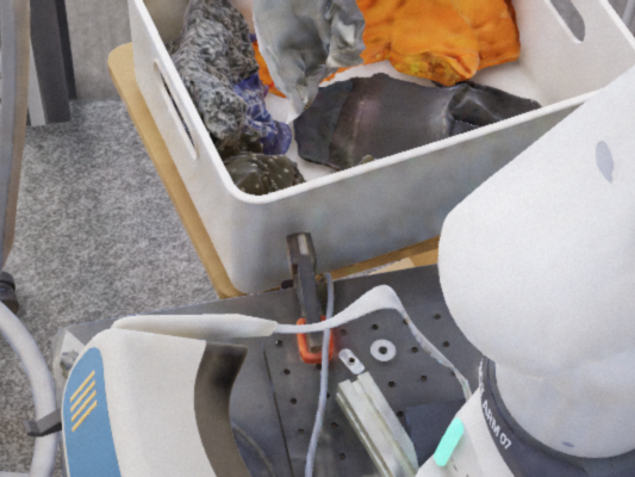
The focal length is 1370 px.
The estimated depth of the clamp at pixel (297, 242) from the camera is 107 cm.
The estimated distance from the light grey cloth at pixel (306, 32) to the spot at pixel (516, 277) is 43 cm.
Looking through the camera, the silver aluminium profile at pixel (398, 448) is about 99 cm away.
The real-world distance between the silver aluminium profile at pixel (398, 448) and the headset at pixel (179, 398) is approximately 23 cm.
